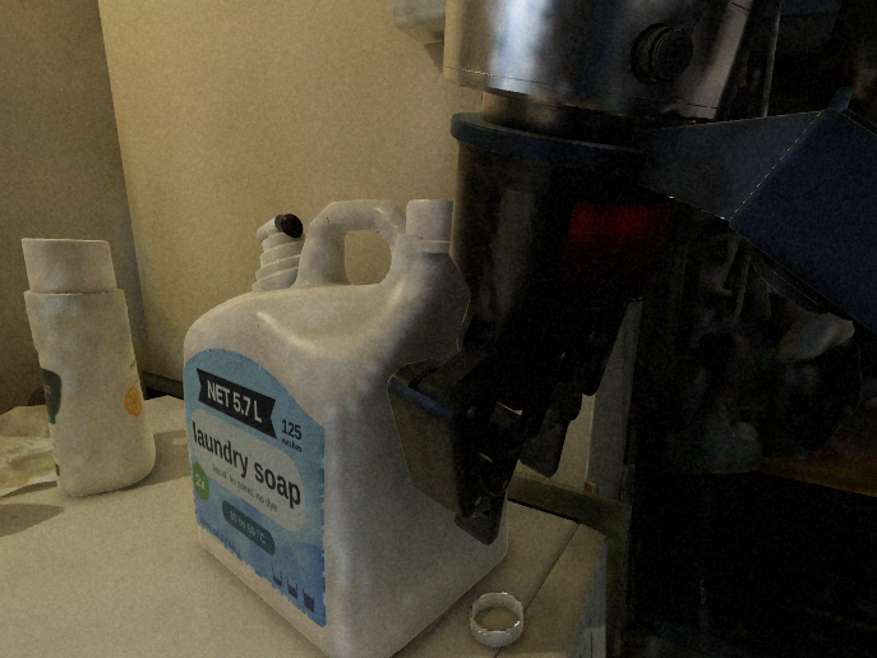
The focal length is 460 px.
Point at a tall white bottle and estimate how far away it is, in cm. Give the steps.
Pixel: (81, 413)
Endpoints: (75, 293), (110, 490)
Size in pixels = √((110 - 75)² + (490 - 293)²) = 200 px
Actual size ≈ 17.9 cm
Distance from the camera = focal length × actual size / size in pixels = 460 × 17.9 / 200 = 41.2 cm
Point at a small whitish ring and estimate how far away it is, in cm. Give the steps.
Pixel: (497, 621)
Endpoints: (496, 591), (496, 646)
Size in pixels = 646 - 591 = 55 px
Actual size ≈ 3.4 cm
Distance from the camera = focal length × actual size / size in pixels = 460 × 3.4 / 55 = 28.4 cm
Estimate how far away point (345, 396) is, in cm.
22.8
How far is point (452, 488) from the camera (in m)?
0.155
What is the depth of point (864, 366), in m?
0.726
